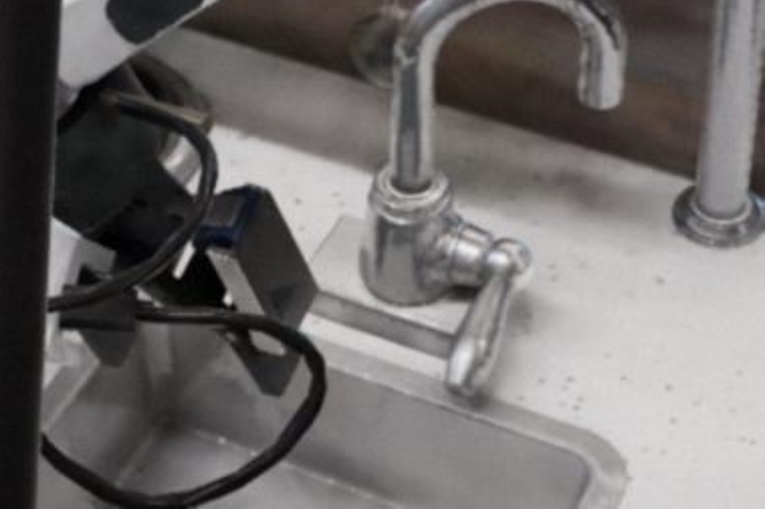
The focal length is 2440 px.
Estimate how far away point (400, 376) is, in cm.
109.1
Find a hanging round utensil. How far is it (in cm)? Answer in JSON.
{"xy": [376, 25], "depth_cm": 114.1}
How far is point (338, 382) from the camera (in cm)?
110.0
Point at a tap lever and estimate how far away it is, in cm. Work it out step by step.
Location: (483, 265)
Edge pixels: (447, 389), (502, 238)
Apparent size = sqrt((502 - 447)^2 + (389 - 238)^2) = 161 px
True size ≈ 7.3 cm
Depth = focal length * true size / apparent size = 2440 * 7.3 / 161 = 110.6 cm
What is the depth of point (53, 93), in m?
0.378
